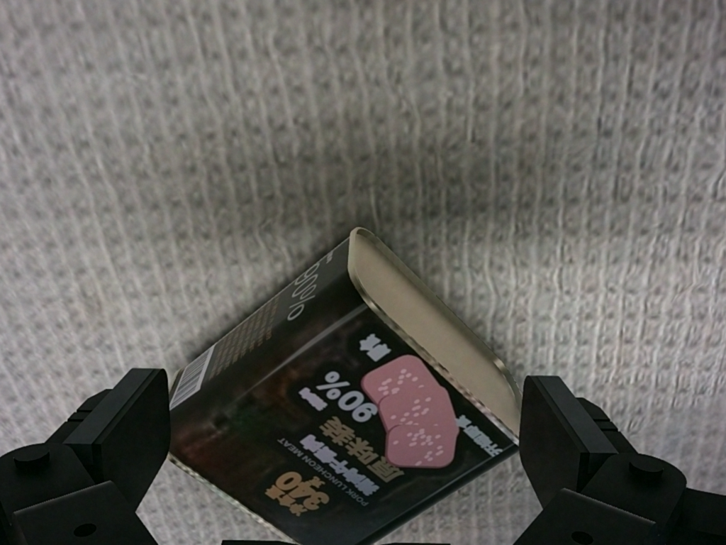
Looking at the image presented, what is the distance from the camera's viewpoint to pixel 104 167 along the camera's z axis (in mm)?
208

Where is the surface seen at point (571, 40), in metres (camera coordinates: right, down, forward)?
(0.062, -0.069, 0.186)

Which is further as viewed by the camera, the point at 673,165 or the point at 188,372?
the point at 188,372

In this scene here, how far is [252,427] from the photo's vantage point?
202 mm

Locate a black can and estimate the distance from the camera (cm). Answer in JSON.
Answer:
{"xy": [408, 424], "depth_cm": 20.1}

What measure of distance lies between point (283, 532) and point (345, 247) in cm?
10.7

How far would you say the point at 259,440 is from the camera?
0.205 m

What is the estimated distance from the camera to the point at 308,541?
0.228m

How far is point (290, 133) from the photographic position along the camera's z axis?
0.201 metres

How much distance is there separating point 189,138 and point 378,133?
61mm

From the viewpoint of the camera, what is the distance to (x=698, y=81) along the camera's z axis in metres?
0.190

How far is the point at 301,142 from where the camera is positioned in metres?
0.203

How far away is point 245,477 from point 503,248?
0.389 feet

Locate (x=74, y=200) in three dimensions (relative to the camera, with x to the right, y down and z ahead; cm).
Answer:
(-9.8, -2.5, 21.3)

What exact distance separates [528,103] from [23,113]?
159 millimetres

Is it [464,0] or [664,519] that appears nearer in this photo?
[664,519]

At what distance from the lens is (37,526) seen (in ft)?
0.250

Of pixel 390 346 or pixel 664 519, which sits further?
pixel 390 346
